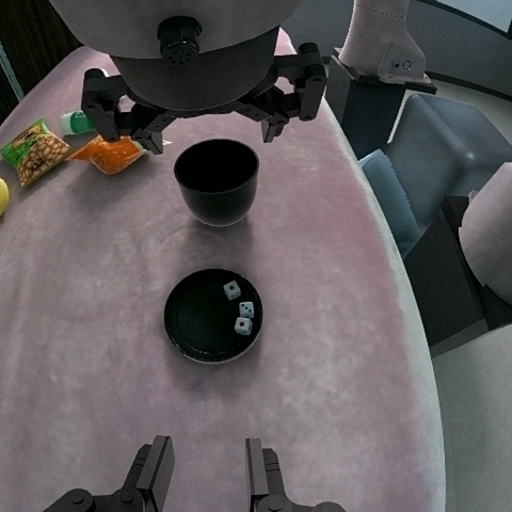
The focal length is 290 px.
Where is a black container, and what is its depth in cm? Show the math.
Location: (211, 334)
Opposite edges: (179, 350), (248, 281)
Size in pixels = sqrt((248 - 179)**2 + (350 - 281)**2) = 98 px
Real size ~ 8.4 cm
Distance from the camera = focal length * real size / size in pixels = 290 * 8.4 / 98 = 24.9 cm
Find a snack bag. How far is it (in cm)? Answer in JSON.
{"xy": [40, 147], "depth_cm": 36.9}
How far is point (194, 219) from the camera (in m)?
0.303
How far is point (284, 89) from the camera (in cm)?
44.7
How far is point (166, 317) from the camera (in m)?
0.237
